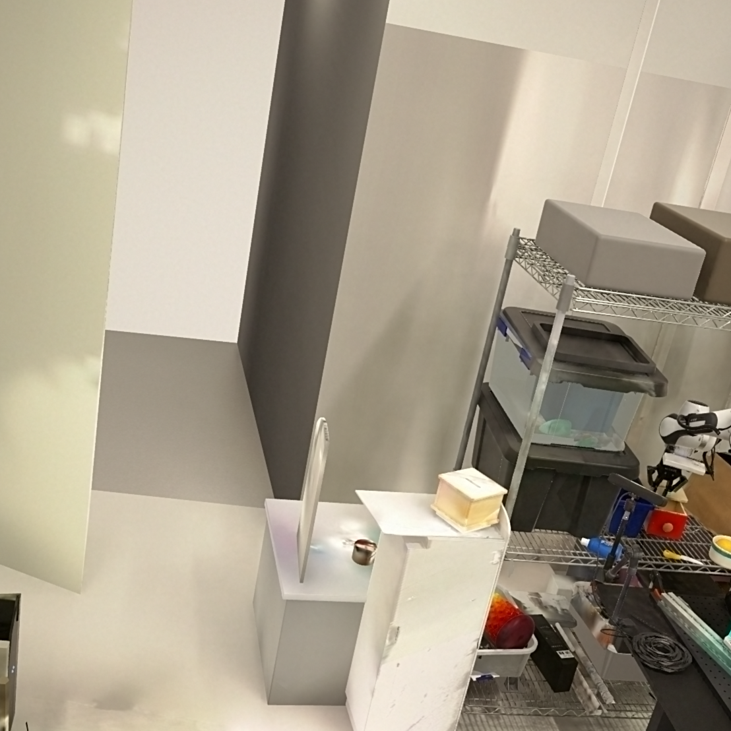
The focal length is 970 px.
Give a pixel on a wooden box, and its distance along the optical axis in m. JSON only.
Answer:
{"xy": [468, 505], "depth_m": 2.788}

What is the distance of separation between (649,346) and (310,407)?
4.619ft

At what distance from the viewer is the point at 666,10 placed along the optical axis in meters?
3.451

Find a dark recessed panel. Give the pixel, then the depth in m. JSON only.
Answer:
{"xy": [578, 342], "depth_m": 3.109}

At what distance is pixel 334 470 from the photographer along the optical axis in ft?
12.811

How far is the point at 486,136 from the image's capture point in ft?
11.466

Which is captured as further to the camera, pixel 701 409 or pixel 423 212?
pixel 423 212

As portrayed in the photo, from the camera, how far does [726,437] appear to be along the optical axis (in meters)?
2.831

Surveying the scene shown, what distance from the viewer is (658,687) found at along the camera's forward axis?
2.404 meters

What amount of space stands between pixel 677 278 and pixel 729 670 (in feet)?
3.467

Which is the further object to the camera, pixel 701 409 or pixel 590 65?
pixel 590 65

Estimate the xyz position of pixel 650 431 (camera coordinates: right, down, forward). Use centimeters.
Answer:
(121.7, 28.1, 414.7)

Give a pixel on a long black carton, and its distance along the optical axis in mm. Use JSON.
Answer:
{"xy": [555, 651], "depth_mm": 3318}

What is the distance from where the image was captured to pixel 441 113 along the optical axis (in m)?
3.429

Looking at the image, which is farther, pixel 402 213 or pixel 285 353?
pixel 285 353

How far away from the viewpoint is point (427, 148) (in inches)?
136.56

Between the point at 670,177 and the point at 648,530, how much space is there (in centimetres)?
137.1

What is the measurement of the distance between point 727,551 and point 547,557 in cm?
129.4

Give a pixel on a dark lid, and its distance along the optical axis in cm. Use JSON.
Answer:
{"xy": [609, 377], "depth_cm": 287.6}

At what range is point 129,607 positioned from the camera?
11.636ft

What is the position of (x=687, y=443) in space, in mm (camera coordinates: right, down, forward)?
(998, 241, 3010)
